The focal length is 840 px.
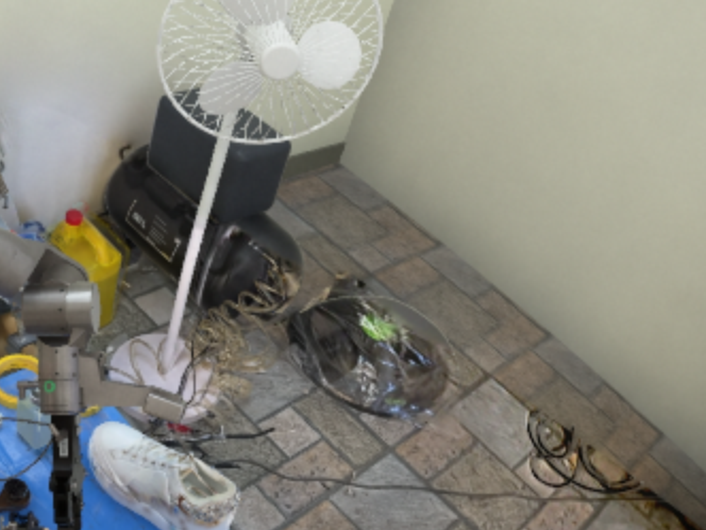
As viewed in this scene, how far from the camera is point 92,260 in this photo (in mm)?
1957

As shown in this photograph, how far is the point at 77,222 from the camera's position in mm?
1980

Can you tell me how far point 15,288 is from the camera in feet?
2.830

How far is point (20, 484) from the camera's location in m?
1.089

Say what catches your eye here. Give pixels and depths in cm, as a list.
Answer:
- white sneaker (179,514): 110.8 cm

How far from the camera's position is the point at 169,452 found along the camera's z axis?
3.797 ft

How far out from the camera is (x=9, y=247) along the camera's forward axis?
0.857m

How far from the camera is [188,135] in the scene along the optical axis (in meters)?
2.026

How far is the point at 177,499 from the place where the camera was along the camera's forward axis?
43.55 inches
